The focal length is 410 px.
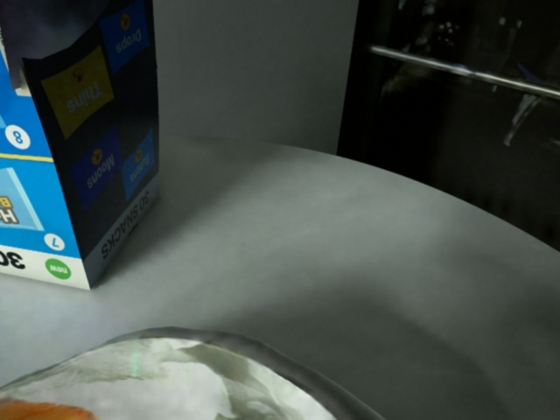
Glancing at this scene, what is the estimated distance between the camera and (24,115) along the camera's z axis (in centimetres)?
25.6

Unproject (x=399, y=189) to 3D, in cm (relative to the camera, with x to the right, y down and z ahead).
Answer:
(14.4, -2.5, 49.6)

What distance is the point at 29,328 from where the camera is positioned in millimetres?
306

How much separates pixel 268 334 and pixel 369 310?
0.088m

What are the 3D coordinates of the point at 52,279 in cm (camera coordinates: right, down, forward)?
(-18.9, 5.8, 34.1)

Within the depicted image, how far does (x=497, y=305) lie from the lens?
1.152 feet

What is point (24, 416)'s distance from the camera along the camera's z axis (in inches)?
8.23

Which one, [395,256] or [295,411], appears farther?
[395,256]

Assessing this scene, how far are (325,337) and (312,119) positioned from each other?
4.129ft

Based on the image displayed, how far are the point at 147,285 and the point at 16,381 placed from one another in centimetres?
15.1

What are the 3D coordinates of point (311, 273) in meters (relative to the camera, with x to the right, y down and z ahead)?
(0.029, 0.057, 0.371)

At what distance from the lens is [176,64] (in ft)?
3.124

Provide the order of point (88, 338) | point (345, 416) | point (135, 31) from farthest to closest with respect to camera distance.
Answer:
point (135, 31)
point (88, 338)
point (345, 416)

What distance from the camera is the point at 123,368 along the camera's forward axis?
8.43 inches

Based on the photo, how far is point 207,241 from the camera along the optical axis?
1.310 ft

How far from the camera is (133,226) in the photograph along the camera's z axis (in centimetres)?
40.5

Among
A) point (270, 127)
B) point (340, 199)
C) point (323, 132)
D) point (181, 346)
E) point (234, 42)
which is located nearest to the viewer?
point (181, 346)

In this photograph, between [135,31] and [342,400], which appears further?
[135,31]

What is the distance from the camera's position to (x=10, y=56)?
23.0cm

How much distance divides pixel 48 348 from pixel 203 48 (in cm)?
85.3

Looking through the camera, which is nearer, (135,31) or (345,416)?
(345,416)

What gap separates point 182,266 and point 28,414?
0.568 feet

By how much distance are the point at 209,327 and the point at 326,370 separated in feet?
0.307
